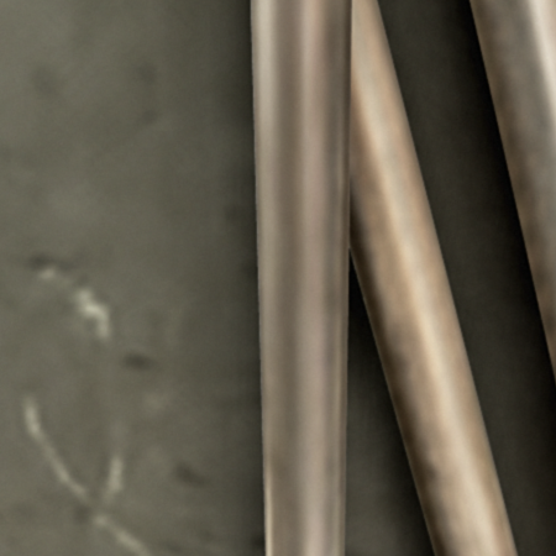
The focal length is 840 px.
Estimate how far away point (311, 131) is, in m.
0.11
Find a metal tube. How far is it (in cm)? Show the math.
Pixel: (315, 251)
Edges: (259, 338), (347, 338)
Apparent size = 347 - 259 = 88 px
True size ≈ 1.3 cm
Depth = focal length * true size / apparent size = 840 * 1.3 / 88 = 12.4 cm
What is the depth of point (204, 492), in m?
0.16
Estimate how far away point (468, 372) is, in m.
0.13
